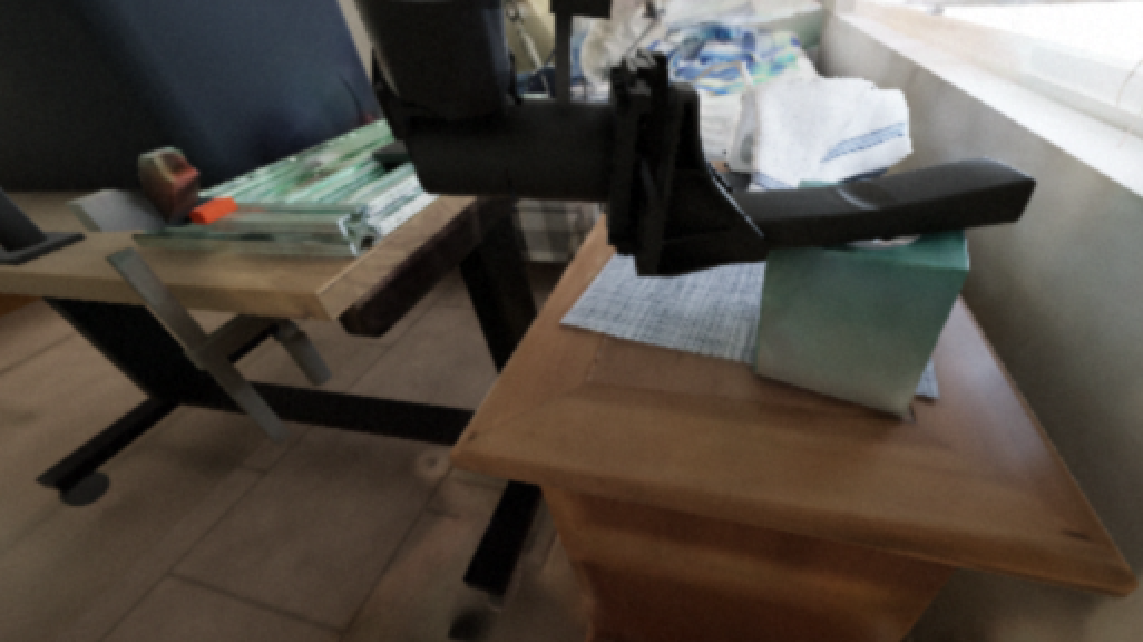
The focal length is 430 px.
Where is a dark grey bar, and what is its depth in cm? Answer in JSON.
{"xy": [812, 226], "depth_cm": 26.5}
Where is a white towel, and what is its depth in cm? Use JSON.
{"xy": [850, 143], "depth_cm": 62.5}
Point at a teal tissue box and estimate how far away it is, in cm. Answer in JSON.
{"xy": [890, 319], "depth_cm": 28.0}
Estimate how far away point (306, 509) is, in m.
0.973
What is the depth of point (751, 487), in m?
0.285
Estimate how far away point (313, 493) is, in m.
1.003
